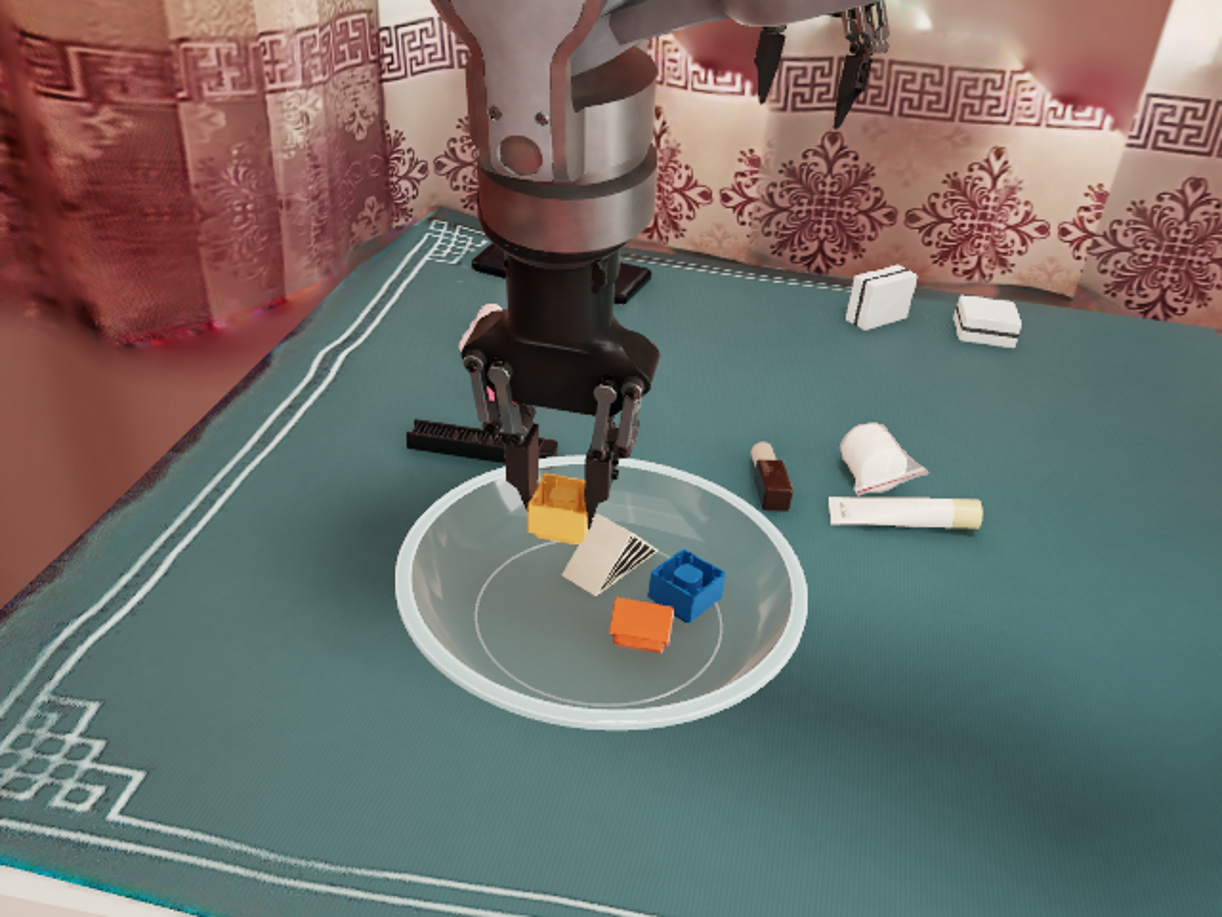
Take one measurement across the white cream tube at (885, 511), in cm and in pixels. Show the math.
Real size: about 8.0 cm
Edge pixels: (830, 511), (954, 513)
Apparent size = sqrt((954 - 830)^2 + (513 - 511)^2) = 124 px
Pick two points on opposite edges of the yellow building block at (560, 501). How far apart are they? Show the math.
Real size: about 3.7 cm
Edge pixels: (554, 540), (565, 477)
Apparent size = sqrt((565 - 554)^2 + (540 - 477)^2) = 64 px
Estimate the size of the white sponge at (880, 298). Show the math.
Real size: about 5.6 cm
Edge pixels: (875, 326), (887, 267)
Apparent size = sqrt((887 - 875)^2 + (326 - 267)^2) = 60 px
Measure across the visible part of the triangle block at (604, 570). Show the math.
Real size: about 4.4 cm
Edge pixels: (591, 593), (628, 529)
Apparent size = sqrt((628 - 591)^2 + (593 - 529)^2) = 74 px
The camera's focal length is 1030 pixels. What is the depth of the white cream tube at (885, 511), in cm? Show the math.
Distance = focal length * real size / apparent size = 1030 * 8.0 / 124 = 66.5 cm
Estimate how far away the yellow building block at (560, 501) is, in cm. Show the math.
Distance = focal length * real size / apparent size = 1030 * 3.7 / 64 = 59.5 cm
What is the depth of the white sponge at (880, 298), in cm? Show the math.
Distance = focal length * real size / apparent size = 1030 * 5.6 / 60 = 96.1 cm
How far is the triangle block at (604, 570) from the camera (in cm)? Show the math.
Distance = focal length * real size / apparent size = 1030 * 4.4 / 74 = 61.2 cm
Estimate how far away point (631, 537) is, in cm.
61.7
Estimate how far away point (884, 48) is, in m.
0.839
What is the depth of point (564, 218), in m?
0.403
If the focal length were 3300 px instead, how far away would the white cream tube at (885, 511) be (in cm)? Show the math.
Distance = focal length * real size / apparent size = 3300 * 8.0 / 124 = 212.9 cm
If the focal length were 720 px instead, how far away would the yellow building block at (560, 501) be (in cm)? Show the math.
Distance = focal length * real size / apparent size = 720 * 3.7 / 64 = 41.6 cm
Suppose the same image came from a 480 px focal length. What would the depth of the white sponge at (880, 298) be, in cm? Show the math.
Distance = focal length * real size / apparent size = 480 * 5.6 / 60 = 44.8 cm
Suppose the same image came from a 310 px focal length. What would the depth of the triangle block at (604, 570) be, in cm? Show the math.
Distance = focal length * real size / apparent size = 310 * 4.4 / 74 = 18.4 cm
